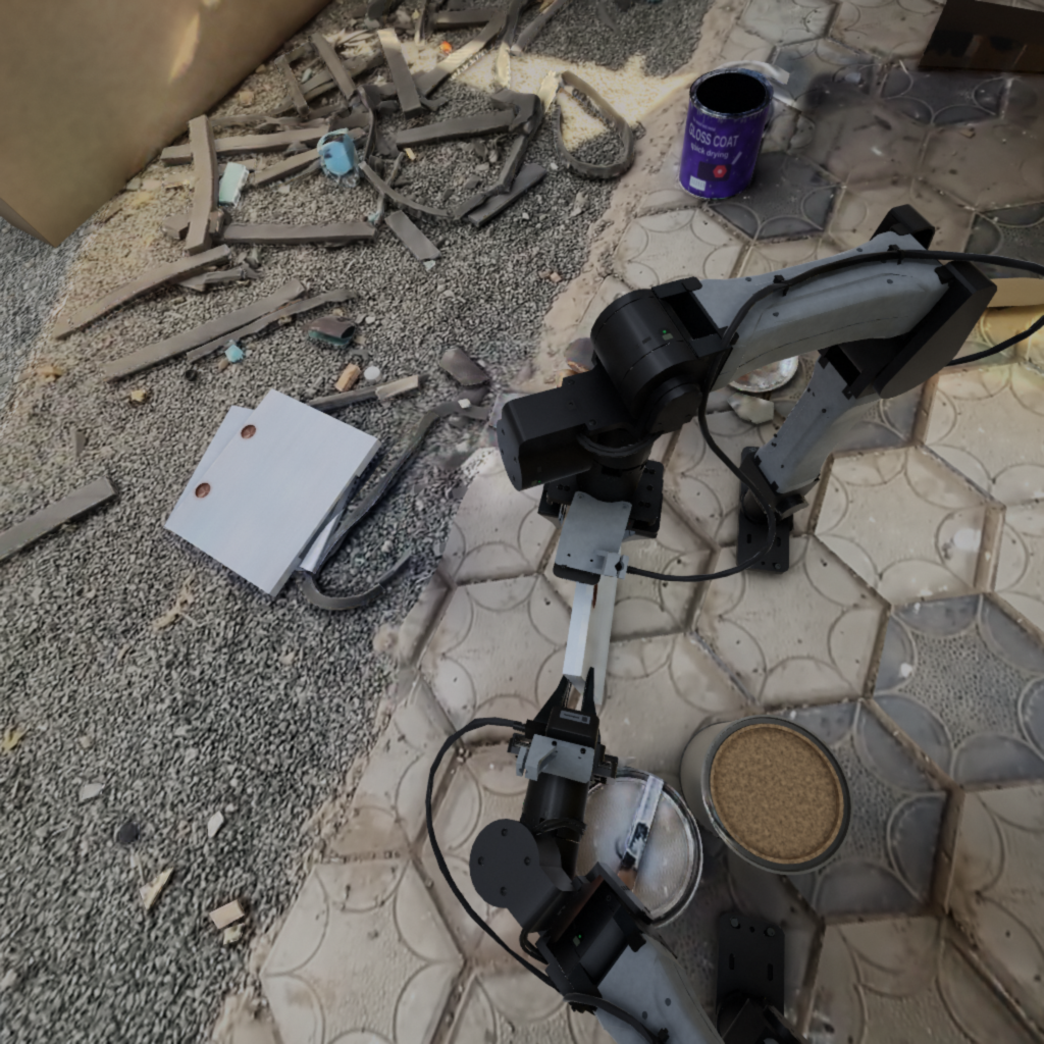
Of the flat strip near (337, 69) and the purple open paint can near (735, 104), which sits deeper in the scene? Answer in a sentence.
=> It would be the flat strip.
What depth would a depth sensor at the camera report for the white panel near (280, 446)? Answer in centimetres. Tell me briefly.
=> Roughly 93.9 centimeters from the viewpoint.
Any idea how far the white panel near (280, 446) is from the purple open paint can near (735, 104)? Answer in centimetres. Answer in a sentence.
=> It comes to 106.0 centimeters.
